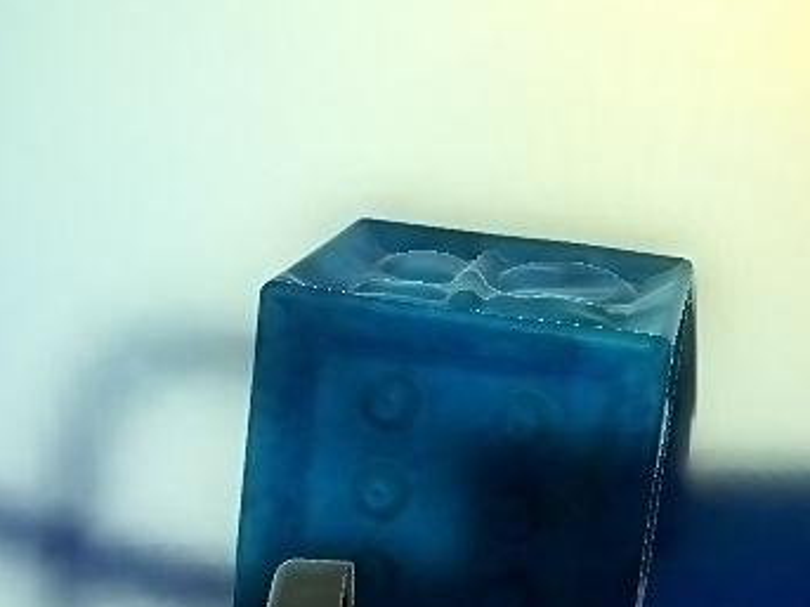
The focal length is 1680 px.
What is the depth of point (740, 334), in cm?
26.4
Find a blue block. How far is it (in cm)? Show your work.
Pixel: (482, 553)
Edges: (248, 431), (658, 493)
Size in the image = √((658 − 248)² + (493 − 431)²) = 415 px
Real size ≈ 5.5 cm
Distance = focal length × real size ÷ size in the image = 1680 × 5.5 ÷ 415 = 22.3 cm
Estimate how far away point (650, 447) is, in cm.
21.5
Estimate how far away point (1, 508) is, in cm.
29.9
